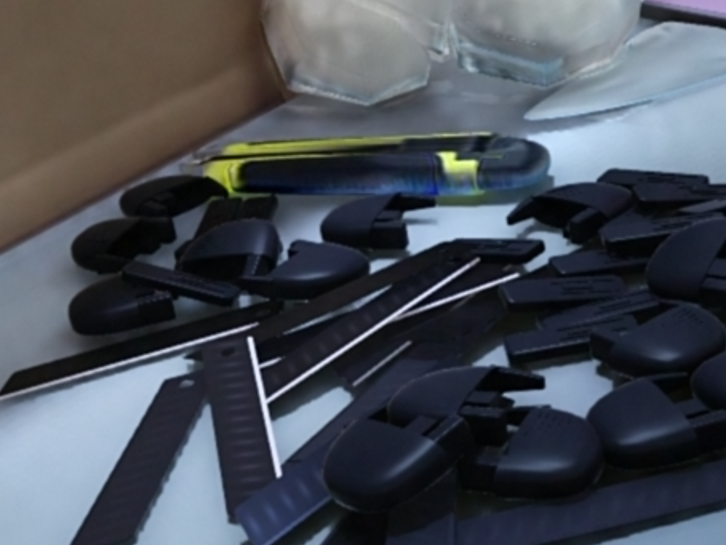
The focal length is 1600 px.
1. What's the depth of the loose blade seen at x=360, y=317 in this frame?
Depth: 51.6 centimetres.
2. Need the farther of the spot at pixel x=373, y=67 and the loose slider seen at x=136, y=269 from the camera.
It would be the spot at pixel x=373, y=67.
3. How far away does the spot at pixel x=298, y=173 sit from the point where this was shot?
It's roughly 64.1 centimetres from the lens.
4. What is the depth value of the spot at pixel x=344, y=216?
It's about 59.0 centimetres away.
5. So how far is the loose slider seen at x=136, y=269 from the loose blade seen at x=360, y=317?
About 9.3 centimetres, straight-line.
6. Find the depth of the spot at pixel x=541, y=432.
About 42.7 centimetres from the camera.
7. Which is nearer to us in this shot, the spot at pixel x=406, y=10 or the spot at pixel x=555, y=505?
It looks like the spot at pixel x=555, y=505 is nearer.
